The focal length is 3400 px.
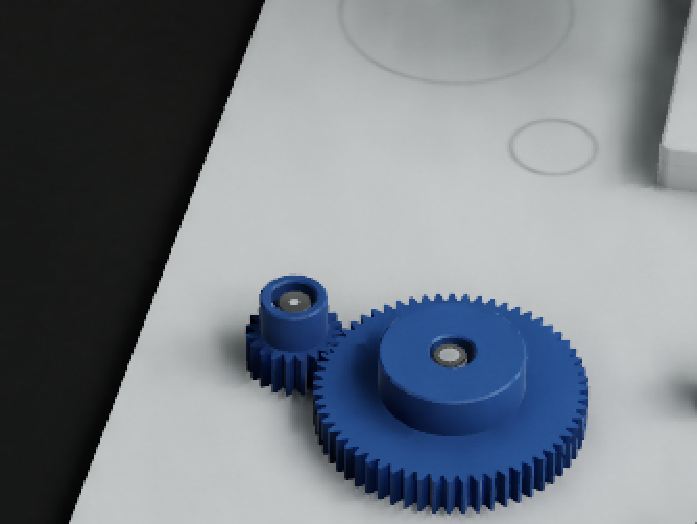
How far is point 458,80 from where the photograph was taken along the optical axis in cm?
87.1

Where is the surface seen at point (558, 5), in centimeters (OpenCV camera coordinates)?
(5.5, -6.7, 89.5)

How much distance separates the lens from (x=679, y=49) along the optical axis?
0.880 m

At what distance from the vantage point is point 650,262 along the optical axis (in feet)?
2.680

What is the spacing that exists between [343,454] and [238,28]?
0.178 meters

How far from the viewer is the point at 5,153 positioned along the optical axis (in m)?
0.861

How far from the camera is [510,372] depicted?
2.486 feet

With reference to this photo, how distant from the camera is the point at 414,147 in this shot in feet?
2.791

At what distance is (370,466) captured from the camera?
0.752 meters

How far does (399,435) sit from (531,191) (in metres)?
0.103

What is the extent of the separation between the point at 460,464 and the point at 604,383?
5.1 centimetres

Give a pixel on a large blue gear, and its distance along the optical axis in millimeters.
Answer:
[391, 376], 757 millimeters

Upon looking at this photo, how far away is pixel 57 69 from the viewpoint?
2.910ft

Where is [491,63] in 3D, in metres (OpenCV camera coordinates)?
(0.037, -0.051, 0.876)

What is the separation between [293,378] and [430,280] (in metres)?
0.050

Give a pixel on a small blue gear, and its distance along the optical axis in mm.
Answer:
(291, 345), 776 mm
